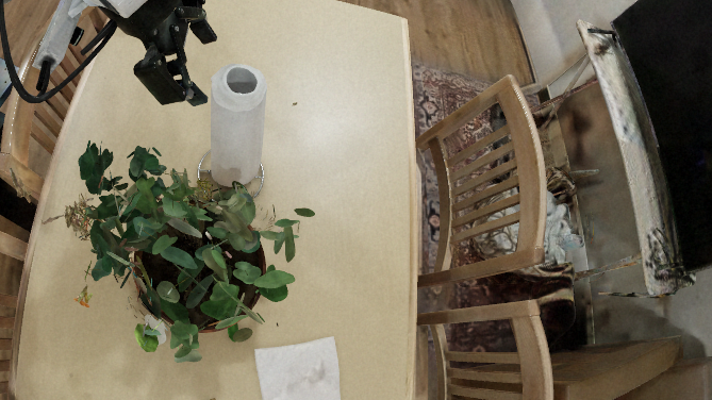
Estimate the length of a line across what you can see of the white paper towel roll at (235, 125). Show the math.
Physical size ≈ 7.6 cm
Edge pixels: (210, 125), (263, 125)
Size in the image = 263 − 210 = 53 px
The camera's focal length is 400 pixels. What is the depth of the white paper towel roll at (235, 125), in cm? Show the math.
Depth = focal length × physical size ÷ size in the image = 400 × 7.6 ÷ 53 = 57.4 cm
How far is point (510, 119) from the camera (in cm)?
91.1
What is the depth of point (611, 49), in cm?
139.4
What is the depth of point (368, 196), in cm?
79.8
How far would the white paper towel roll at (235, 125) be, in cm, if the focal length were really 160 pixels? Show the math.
Depth = focal length × physical size ÷ size in the image = 160 × 7.6 ÷ 53 = 22.9 cm
